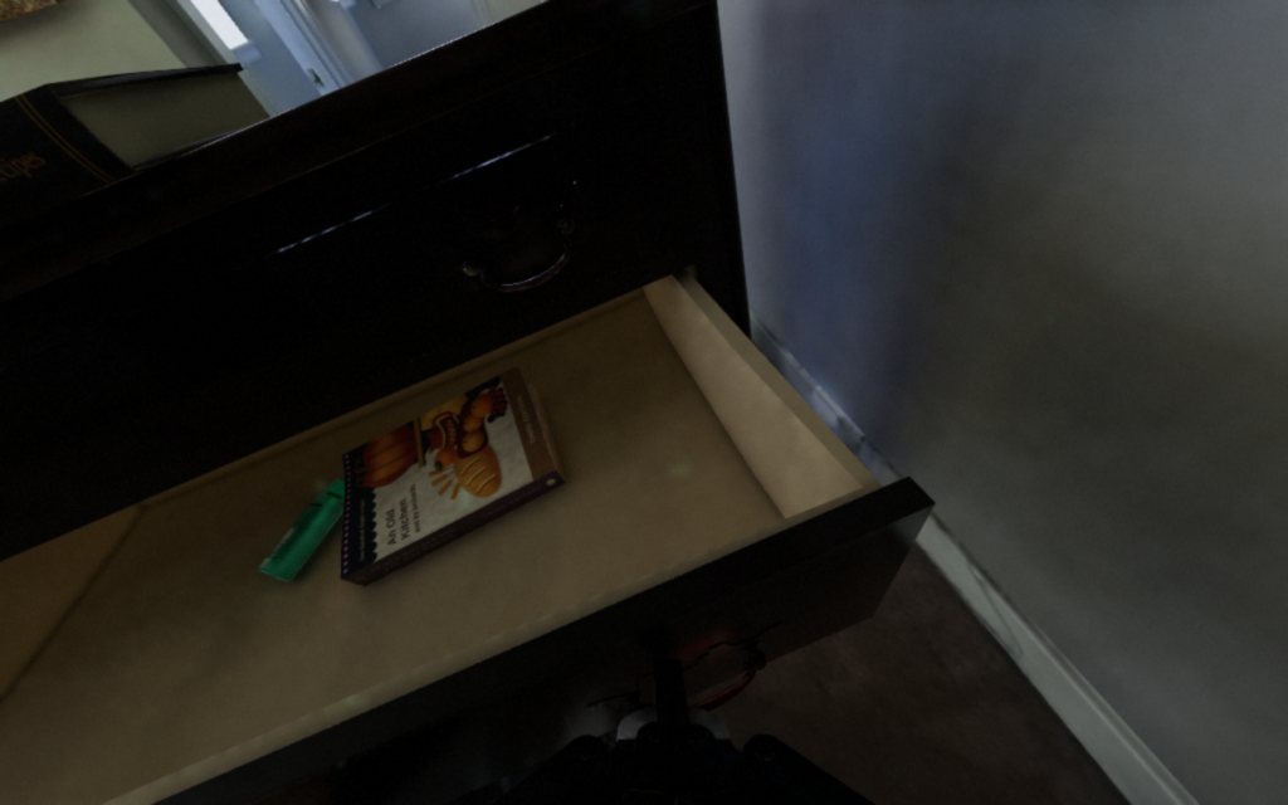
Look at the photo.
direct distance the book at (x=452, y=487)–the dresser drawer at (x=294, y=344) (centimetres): 16
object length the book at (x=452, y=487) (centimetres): 20
